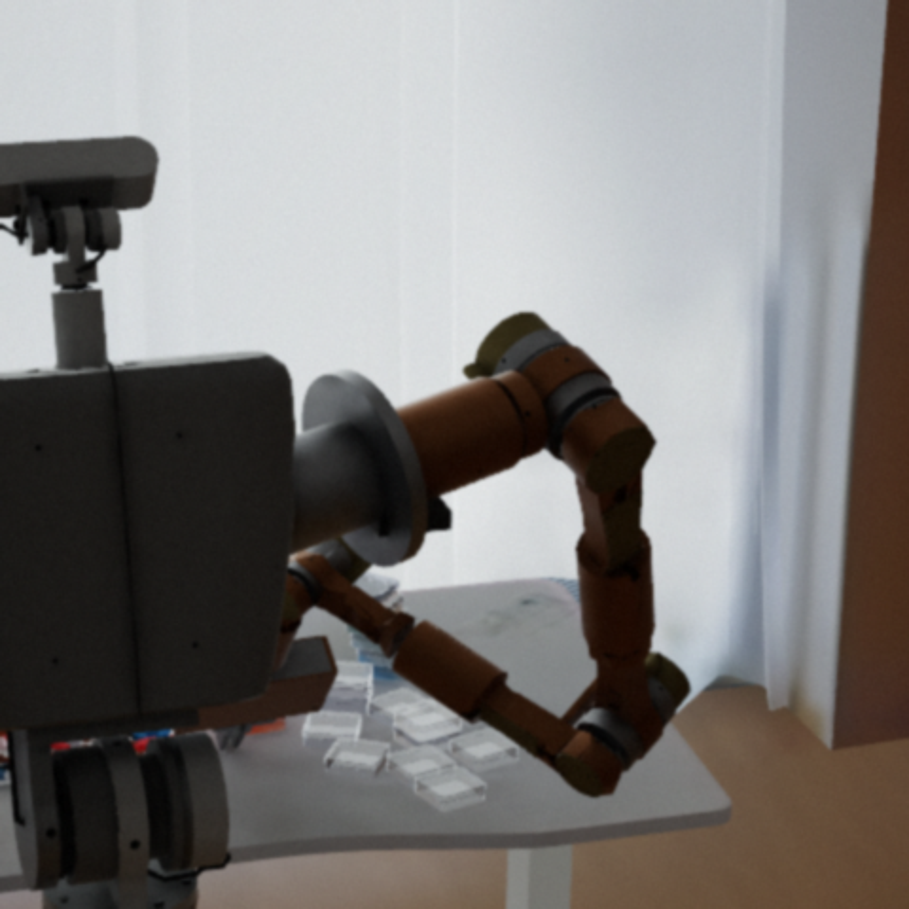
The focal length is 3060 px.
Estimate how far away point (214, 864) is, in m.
2.45
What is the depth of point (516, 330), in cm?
261.5
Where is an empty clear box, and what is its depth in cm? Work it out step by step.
Location: (324, 724)
Endpoints: (303, 729), (359, 729)
Span in the image = 359 − 303 = 56 px
Real span ≈ 5.8 cm
Distance from the camera = focal length × real span ÷ span in the image = 3060 × 5.8 ÷ 56 = 316.9 cm
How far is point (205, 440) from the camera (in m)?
2.36
